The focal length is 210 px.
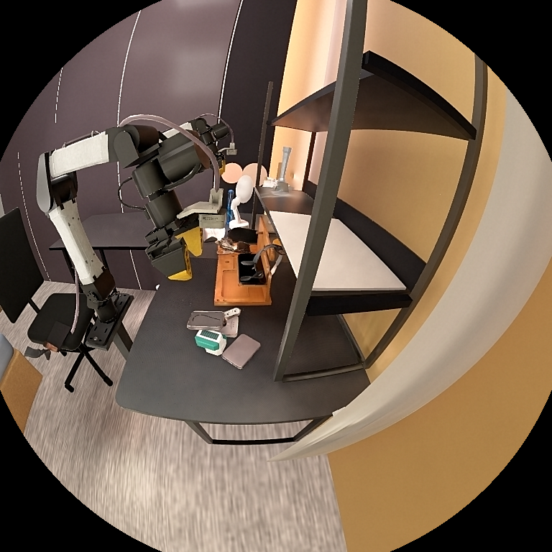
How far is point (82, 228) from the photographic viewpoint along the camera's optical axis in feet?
1.01

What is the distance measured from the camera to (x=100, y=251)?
1222 mm

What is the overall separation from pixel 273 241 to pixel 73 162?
0.85m

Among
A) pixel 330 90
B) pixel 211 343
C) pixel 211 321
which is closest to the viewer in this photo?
pixel 330 90

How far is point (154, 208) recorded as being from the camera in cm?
27.1

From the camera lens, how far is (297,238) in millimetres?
438

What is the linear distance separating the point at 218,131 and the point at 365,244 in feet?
2.39

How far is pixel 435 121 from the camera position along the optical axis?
0.18 meters

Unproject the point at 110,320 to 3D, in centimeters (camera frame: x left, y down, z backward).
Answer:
(45.1, 12.0, -42.4)

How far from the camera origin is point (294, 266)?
345 millimetres

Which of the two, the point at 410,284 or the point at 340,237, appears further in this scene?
the point at 340,237

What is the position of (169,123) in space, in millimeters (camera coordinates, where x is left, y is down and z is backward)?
(123, -177, -170)

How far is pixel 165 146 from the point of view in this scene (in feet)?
0.75

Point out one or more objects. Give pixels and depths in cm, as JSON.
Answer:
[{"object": "grey curved band", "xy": [256, 275], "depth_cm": 54.9}, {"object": "wooden organizer", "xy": [246, 296], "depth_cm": 62.6}, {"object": "white oval-headed stand", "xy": [246, 185], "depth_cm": 92.8}, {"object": "flat rounded slab", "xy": [249, 347], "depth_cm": 47.8}, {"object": "grey rectangular case", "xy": [215, 323], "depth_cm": 46.4}]

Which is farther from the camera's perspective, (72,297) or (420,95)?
(72,297)

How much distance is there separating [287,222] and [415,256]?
12.45 inches

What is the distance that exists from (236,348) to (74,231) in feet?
1.55

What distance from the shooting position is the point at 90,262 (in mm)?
335
